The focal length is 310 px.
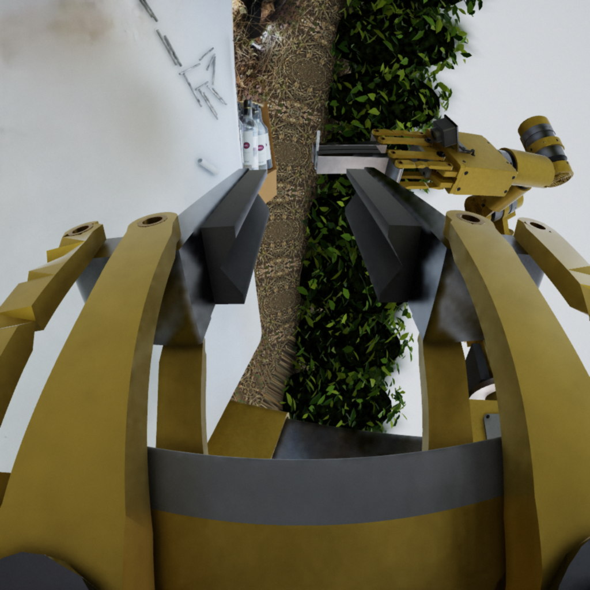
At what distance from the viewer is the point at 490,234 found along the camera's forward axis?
0.144ft

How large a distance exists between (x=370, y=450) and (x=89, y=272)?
53.7 cm

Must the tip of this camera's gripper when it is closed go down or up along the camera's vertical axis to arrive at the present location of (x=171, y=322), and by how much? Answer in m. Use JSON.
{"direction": "down", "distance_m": 0.049}

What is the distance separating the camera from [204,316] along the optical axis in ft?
0.22

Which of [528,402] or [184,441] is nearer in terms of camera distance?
[528,402]

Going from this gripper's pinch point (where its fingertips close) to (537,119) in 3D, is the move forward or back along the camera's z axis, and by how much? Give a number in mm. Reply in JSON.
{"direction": "forward", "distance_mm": 191}

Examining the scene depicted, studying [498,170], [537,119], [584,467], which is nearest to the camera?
[584,467]

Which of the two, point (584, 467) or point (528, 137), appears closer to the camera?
point (584, 467)

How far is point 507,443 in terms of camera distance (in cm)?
1.8

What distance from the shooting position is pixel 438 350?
6.0 centimetres

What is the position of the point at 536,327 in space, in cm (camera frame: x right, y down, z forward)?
(2.4, 0.3, 2.4)

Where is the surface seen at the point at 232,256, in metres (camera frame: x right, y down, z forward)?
(-0.016, -0.010, 0.076)

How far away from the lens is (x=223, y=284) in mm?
71

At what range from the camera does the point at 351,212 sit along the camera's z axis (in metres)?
0.12

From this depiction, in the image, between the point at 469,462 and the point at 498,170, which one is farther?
the point at 498,170

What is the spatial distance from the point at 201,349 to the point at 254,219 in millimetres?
57

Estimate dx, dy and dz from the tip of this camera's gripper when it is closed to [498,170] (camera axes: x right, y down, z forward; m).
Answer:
(0.222, -0.096, 0.149)

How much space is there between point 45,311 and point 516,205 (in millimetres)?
798

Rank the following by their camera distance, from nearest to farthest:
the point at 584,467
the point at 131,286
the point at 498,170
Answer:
the point at 584,467
the point at 131,286
the point at 498,170

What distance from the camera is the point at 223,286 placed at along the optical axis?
0.233 feet

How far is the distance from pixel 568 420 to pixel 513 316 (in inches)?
0.51

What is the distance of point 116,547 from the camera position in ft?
0.03

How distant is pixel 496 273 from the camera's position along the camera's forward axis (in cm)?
3.3

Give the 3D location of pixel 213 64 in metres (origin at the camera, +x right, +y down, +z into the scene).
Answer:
(-0.107, -0.301, 0.314)

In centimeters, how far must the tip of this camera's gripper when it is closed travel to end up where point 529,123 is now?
46.9

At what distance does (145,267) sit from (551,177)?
1.618 feet
